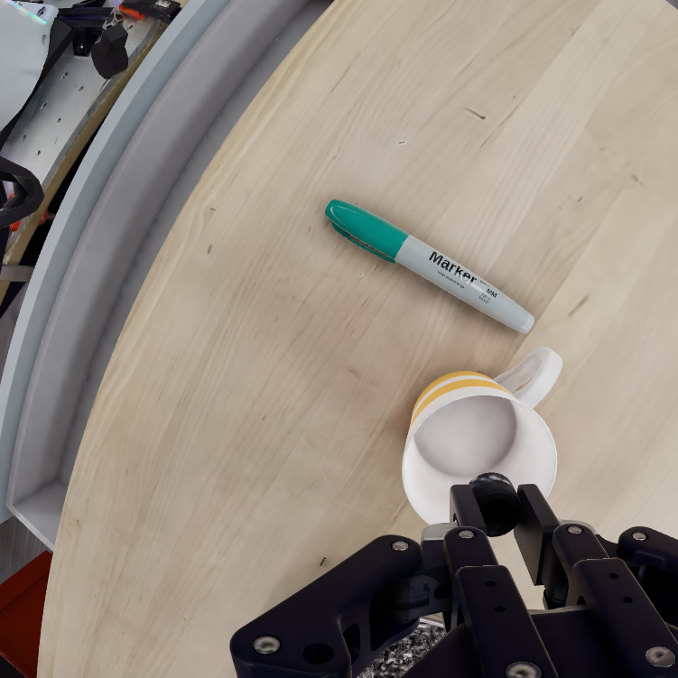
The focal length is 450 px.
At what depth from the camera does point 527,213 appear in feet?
0.831

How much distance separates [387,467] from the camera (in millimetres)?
282

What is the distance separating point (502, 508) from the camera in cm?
15.3

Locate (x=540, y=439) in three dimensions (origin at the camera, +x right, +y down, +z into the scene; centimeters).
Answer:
(9.8, 4.9, 20.3)

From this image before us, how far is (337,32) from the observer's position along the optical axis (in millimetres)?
263

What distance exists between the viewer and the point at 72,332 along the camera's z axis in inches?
16.79

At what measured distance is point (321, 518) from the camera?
293 mm

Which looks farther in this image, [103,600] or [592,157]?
[103,600]

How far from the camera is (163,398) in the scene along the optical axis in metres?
0.305

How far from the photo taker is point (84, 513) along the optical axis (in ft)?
1.086

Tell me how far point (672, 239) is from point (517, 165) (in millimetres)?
115

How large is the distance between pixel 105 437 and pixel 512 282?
0.312 m

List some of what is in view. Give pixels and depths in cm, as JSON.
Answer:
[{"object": "marker", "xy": [431, 265], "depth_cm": 24.6}]

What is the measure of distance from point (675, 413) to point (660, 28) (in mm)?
289

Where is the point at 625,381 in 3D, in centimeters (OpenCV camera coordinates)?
(18.3, 2.4, 25.0)

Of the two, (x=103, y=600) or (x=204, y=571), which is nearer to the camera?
(x=204, y=571)

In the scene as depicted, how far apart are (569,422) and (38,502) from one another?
1.926 ft

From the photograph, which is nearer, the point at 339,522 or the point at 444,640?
the point at 444,640
